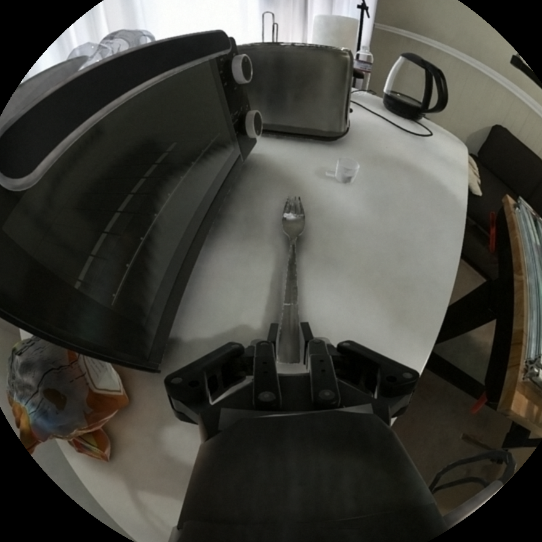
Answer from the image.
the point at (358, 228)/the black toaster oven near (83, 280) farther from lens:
The point at (358, 228)
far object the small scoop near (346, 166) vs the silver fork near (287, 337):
The small scoop
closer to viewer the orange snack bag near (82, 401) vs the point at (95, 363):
The orange snack bag near (82, 401)
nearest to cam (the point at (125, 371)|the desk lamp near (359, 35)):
The point at (125, 371)
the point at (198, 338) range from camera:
7.9 inches
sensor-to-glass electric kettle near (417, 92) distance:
14.4 inches
